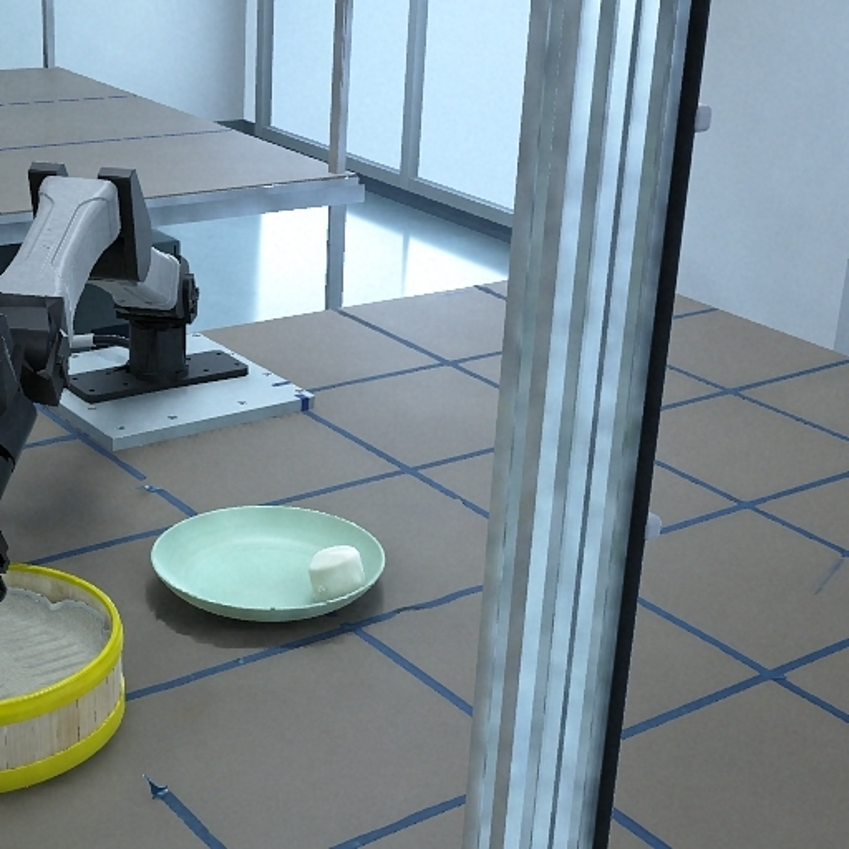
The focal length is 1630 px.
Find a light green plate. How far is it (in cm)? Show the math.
Pixel: (226, 581)
Endpoints: (152, 563), (384, 563)
Span in pixels = 384 - 152 = 232 px
Real span ≈ 19.6 cm
Distance from the camera = focal length * real span / span in pixels = 1630 * 19.6 / 232 = 137.7 cm
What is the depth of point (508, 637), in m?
0.72
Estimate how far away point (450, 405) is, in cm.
183.2
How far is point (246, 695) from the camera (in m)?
1.23
